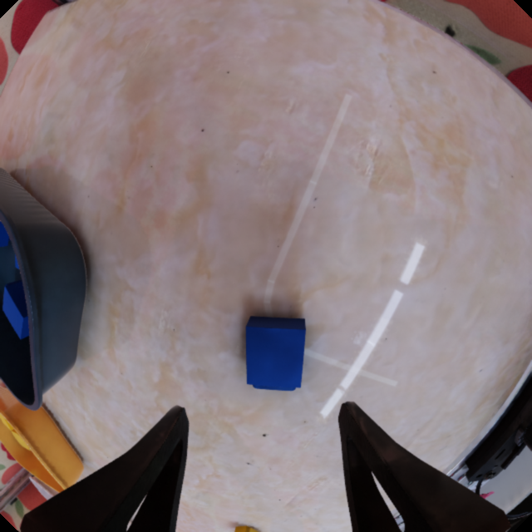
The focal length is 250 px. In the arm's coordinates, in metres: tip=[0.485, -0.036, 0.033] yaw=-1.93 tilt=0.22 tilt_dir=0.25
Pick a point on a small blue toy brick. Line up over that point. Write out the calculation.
Small blue toy brick: pixel (278, 337)
Where the gripper would land: (272, 363)
Gap right in the image ≈ 0.002 m
Gap up in the image ≈ 0.017 m
Image right, in the arm's axes = (cos(yaw), sin(yaw)) = (cos(-1.93), sin(-1.93)) = (-0.352, -0.936)
Image up, in the arm's axes = (-sin(yaw), cos(yaw)) = (0.936, -0.352)
Move = gap right × image right + gap up × image up = 0.002 × (-0.352, -0.936) + 0.017 × (0.936, -0.352) = (0.015, -0.008) m
Target = tip + move = (0.485, -0.036) + (0.015, -0.008) = (0.500, -0.044) m
Length of the move = √(0.015² + (-0.008)²) = 0.017 m
Lined up before moving (within 0.02 m)? 0.017 < 0.02, so yes
